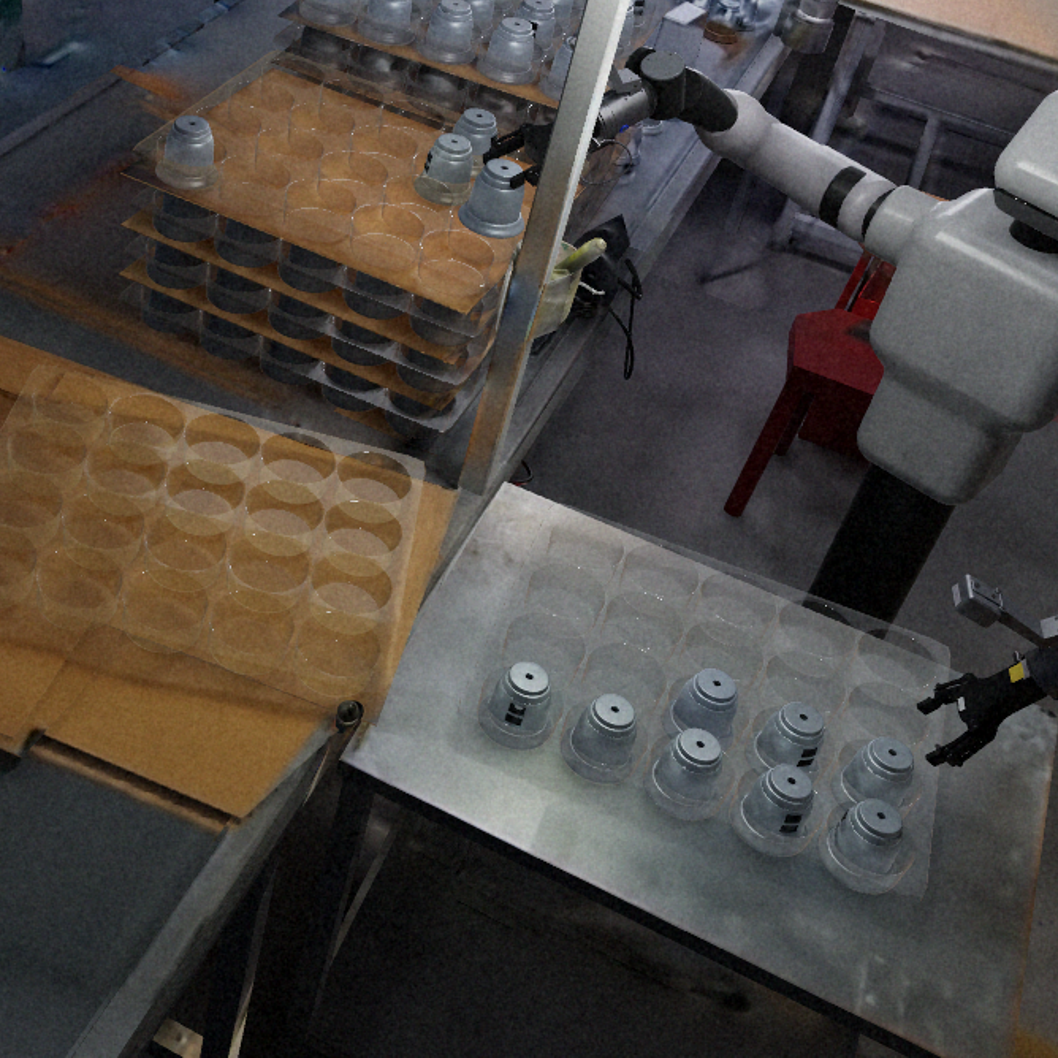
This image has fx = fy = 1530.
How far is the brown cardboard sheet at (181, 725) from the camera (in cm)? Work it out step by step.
Real span: about 26.6 cm
Edge pixels: (82, 691), (299, 767)
Span in the image = sqrt((299 - 82)^2 + (767 - 691)^2) = 230 px
Distance = focal length * real span / span in the image = 1530 * 26.6 / 230 = 176.9 cm
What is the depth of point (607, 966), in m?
2.326
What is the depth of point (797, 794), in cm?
173.3
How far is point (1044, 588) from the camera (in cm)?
339.5
